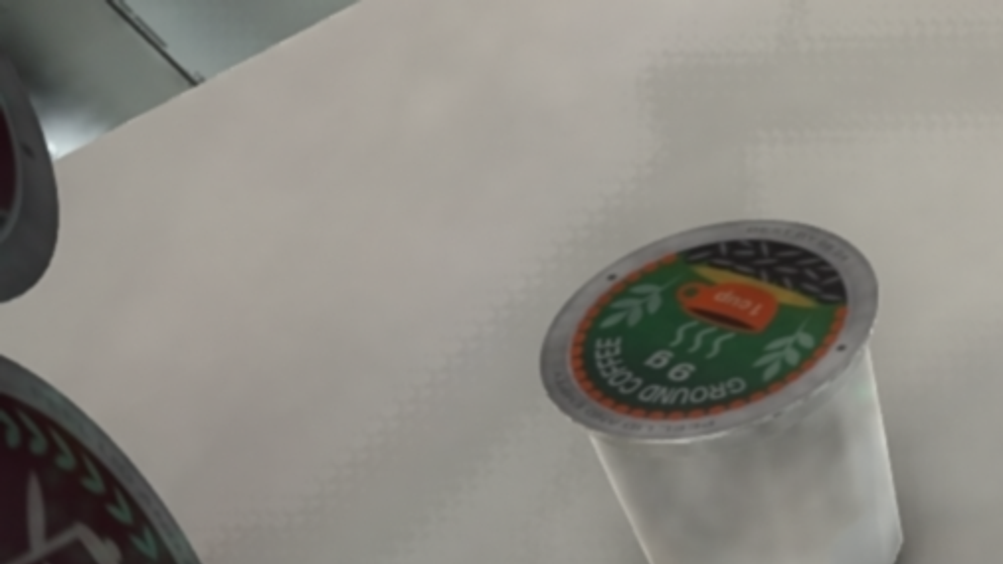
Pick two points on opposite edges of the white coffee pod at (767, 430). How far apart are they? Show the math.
Real span ~ 4.2 cm
Edges: (593, 446), (882, 420)
Span in pixels = sqrt((882 - 593)**2 + (446 - 420)**2) = 290 px
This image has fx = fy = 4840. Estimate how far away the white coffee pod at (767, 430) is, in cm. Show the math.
Distance from the camera = focal length * real span / span in pixels = 4840 * 4.2 / 290 = 70.1 cm
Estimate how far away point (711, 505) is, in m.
0.692
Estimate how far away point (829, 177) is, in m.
0.802
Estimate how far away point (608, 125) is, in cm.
82.7
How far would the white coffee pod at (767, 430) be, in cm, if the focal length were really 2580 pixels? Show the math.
Distance from the camera = focal length * real span / span in pixels = 2580 * 4.2 / 290 = 37.4 cm
